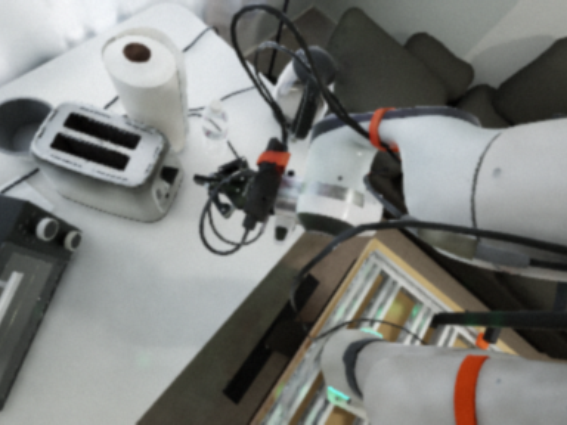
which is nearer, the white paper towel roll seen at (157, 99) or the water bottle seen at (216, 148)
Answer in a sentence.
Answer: The white paper towel roll is closest.
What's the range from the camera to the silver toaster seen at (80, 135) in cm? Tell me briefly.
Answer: Maybe 60.1 cm.
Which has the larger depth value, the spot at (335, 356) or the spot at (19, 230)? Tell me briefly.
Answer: The spot at (335, 356), I'd say.
